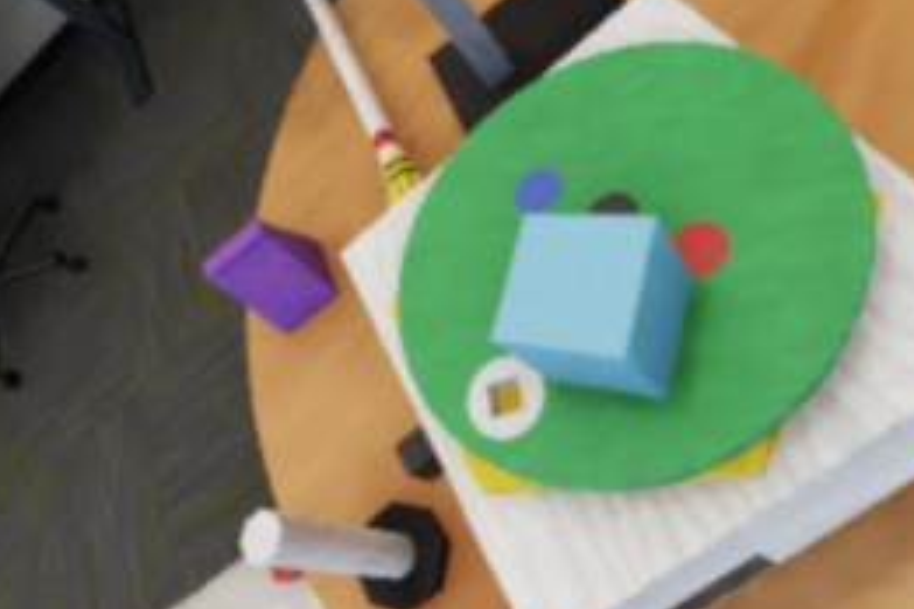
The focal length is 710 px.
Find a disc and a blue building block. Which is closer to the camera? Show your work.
Disc: pixel (649, 152), depth ≈ 17.8 cm
Blue building block: pixel (621, 292), depth ≈ 13.5 cm
Compare the depths: 13.5 < 17.8
Closer: blue building block
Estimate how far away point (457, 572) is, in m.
0.27
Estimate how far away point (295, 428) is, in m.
0.34
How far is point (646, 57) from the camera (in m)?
0.19
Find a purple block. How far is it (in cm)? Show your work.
Pixel: (295, 260)
Opposite edges: (233, 238), (325, 305)
Apparent size = √((325 - 233)² + (305 - 238)²) = 114 px
Real size ≈ 5.5 cm
Depth = focal length · real size / apparent size = 710 · 5.5 / 114 = 34.3 cm
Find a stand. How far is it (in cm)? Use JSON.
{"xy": [478, 82], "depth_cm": 33.8}
